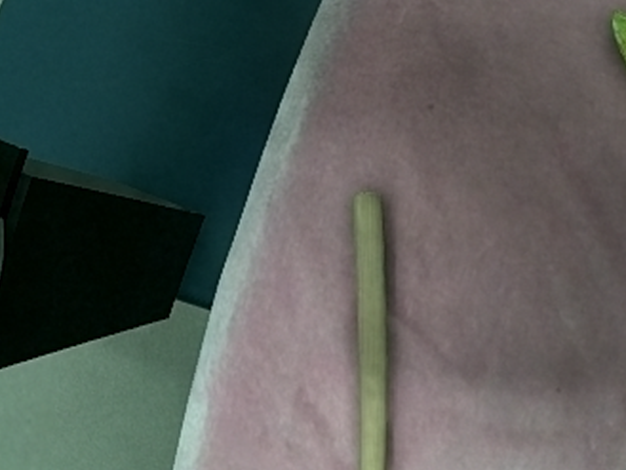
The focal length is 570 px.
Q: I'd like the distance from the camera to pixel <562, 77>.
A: About 306 millimeters.
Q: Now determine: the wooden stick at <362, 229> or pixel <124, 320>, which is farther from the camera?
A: Pixel <124, 320>.
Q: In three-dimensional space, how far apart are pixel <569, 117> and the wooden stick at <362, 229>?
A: About 139 millimeters.
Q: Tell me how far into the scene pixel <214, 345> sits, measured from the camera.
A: About 324 millimeters.
